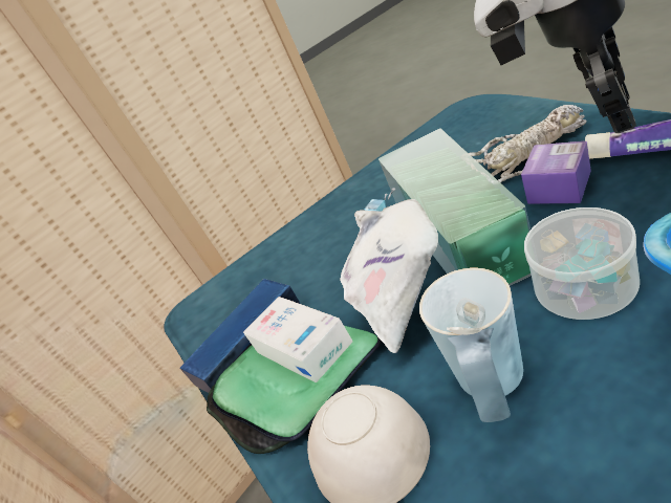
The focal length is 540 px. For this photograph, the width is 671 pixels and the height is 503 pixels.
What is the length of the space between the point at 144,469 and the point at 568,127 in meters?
1.134

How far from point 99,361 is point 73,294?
15.6 centimetres

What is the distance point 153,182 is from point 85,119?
0.584 feet

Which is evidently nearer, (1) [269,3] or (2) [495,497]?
(2) [495,497]

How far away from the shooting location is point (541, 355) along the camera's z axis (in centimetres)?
52.1

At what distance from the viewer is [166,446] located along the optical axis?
1270 mm

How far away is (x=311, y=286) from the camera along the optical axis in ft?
2.462

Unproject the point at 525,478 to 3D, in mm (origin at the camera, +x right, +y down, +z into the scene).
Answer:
(155, 185, 439)

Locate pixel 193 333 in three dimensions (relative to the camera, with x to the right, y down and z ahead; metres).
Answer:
(-0.205, 0.119, 0.775)

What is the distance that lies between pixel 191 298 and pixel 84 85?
47.6 centimetres

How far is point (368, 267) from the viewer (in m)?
0.594

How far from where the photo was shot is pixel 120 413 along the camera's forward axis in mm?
1176

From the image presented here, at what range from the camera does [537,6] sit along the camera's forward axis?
1.626 feet

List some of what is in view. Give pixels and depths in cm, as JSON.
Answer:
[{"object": "white bag", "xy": [391, 257], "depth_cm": 56.8}, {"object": "light blue cup", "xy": [500, 361], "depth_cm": 46.8}, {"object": "purple small box", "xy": [556, 170], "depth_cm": 65.4}, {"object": "white milk carton", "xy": [321, 344], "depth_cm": 58.1}, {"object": "cream bowl", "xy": [353, 460], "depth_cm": 45.4}, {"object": "green rectangular pouch", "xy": [275, 414], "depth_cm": 57.7}]

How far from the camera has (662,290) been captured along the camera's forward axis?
524 millimetres

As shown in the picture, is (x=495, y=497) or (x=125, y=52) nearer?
(x=495, y=497)

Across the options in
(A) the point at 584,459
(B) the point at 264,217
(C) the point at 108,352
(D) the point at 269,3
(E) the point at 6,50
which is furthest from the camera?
(B) the point at 264,217

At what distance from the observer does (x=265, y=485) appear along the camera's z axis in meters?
0.535
